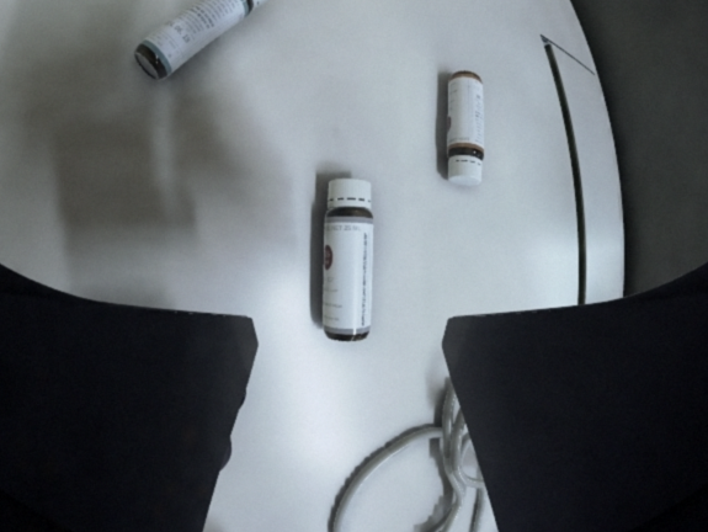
What's the range from the camera to the light grey power cord at (452, 450)? Answer: Along the camera's viewing axis, the light grey power cord at (452, 450) is 19.1 centimeters out.
Which object has the greater depth, the spot at pixel (459, 1) or the spot at pixel (233, 469)? Answer: Of the spot at pixel (459, 1) and the spot at pixel (233, 469), the one sitting further away is the spot at pixel (459, 1).
Estimate, in the real 3D scene, the distance from the bottle at (352, 304) to the spot at pixel (459, 1). Answer: Measured point to point, the bottle at (352, 304) and the spot at pixel (459, 1) are 27.2 centimeters apart.
Which is the closer of the two, the spot at pixel (490, 320) or the bottle at (352, 304)? Answer: Comparing how far the spot at pixel (490, 320) and the bottle at (352, 304) are from the camera, the nearer is the spot at pixel (490, 320).
i need the depth for the spot at pixel (196, 62) Answer: The camera sees the spot at pixel (196, 62) at a depth of 13.1 centimeters.
Checking: how far is the spot at pixel (549, 96) from my camera right now? Answer: The spot at pixel (549, 96) is at a depth of 25.6 centimeters.
